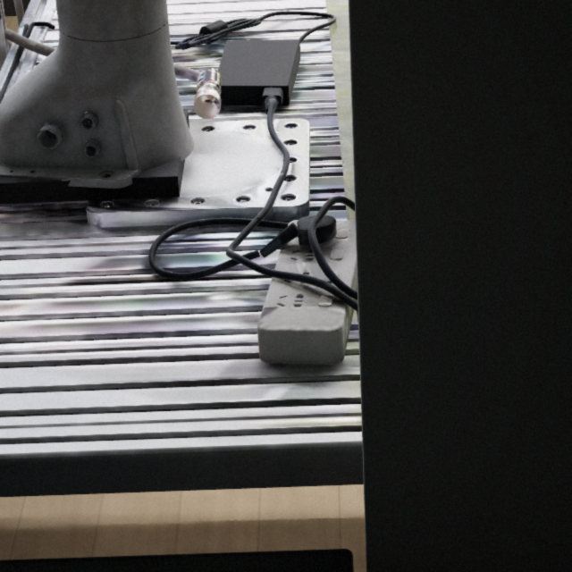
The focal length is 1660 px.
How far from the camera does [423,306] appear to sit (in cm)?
117.5

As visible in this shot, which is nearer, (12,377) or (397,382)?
(397,382)

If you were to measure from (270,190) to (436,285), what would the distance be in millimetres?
542

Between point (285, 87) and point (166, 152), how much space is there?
25.9cm

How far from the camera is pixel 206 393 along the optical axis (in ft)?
4.529

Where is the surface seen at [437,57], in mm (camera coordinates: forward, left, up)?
(1085, -99, 149)

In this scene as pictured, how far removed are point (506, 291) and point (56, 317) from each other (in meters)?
0.500

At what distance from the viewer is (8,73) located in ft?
6.707

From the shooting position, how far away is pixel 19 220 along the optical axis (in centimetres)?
168.9

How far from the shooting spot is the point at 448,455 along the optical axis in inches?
48.69

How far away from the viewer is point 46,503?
8.293 ft

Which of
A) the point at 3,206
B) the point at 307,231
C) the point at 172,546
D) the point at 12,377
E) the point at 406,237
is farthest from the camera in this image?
the point at 172,546

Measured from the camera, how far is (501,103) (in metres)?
1.101

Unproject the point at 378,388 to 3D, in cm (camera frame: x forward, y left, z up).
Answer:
(120.8, -6.7, -7.4)

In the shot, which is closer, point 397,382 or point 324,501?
point 397,382

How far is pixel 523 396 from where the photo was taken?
121.3cm

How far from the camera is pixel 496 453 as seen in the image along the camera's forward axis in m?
1.237

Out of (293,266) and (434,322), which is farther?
(293,266)

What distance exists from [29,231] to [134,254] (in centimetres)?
11.8

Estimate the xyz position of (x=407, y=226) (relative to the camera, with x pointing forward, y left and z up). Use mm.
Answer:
(1145, -84, 41)

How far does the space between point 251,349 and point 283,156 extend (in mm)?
355

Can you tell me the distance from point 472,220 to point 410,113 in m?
0.091

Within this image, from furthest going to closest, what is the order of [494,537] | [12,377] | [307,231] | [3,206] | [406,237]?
[3,206] > [307,231] > [12,377] > [494,537] > [406,237]
